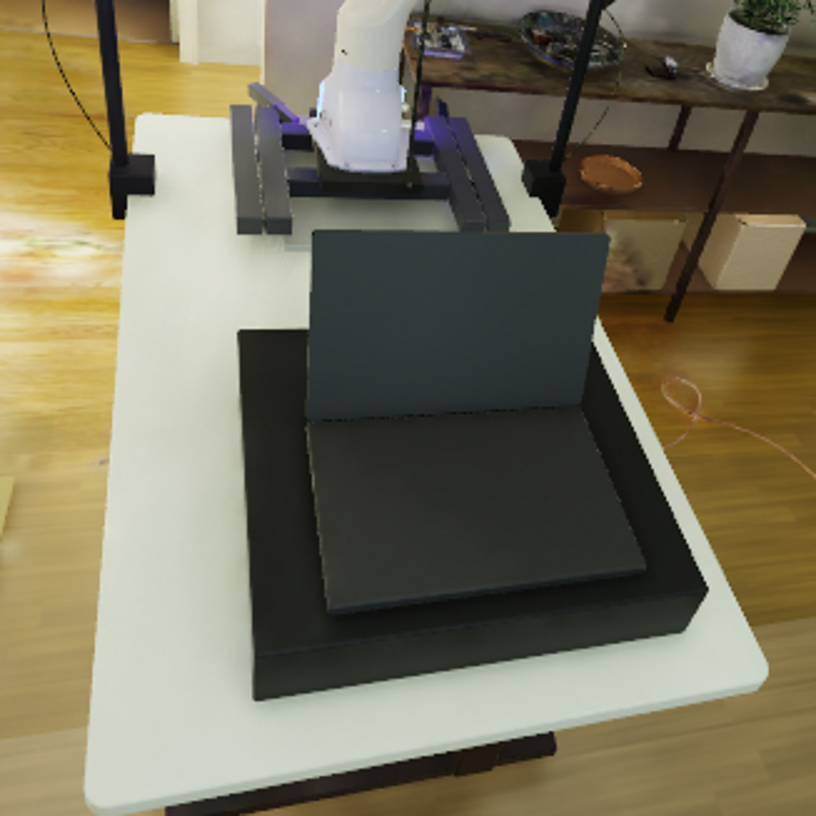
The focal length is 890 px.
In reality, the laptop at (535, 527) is thirty-four centimetres wide.
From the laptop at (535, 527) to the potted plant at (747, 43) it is one hundred sixty-five centimetres.
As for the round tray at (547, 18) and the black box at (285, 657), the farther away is the round tray.
